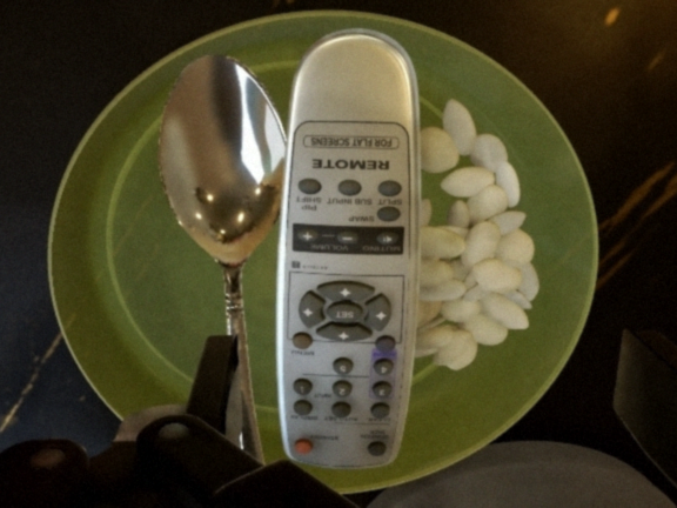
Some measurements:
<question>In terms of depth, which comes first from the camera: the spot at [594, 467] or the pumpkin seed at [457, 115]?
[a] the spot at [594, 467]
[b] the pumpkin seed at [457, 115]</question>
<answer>b</answer>
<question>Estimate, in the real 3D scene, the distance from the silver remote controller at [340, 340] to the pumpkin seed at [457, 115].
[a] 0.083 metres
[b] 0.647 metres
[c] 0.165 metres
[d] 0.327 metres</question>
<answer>a</answer>
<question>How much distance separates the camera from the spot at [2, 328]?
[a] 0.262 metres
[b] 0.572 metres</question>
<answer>a</answer>
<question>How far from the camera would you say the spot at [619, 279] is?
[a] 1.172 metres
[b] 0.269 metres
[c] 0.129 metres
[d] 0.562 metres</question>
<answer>b</answer>
